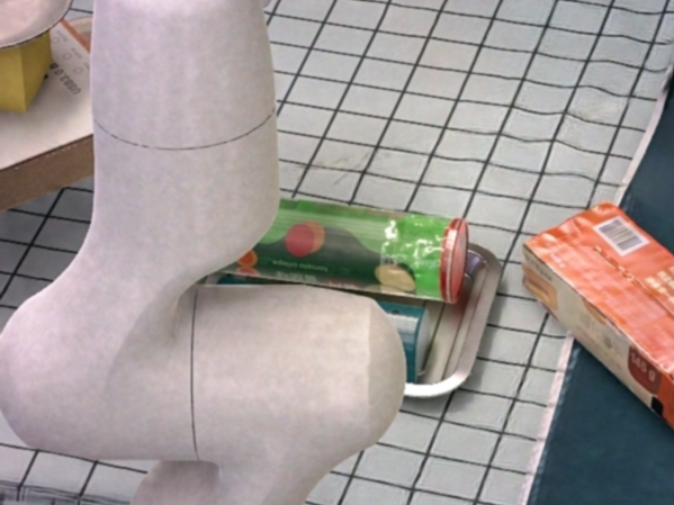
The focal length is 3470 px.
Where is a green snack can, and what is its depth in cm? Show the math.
Pixel: (289, 245)
Edge pixels: (330, 286), (341, 204)
Apparent span = sqrt((341 - 330)^2 + (286 - 204)^2) = 83 px
Actual span ≈ 6.4 cm
Depth = focal length * actual span / apparent span = 3470 * 6.4 / 83 = 267.6 cm
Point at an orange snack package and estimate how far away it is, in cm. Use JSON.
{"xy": [618, 313], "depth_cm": 263.2}
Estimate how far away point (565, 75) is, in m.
2.939
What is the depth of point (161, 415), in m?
2.128
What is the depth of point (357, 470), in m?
2.583
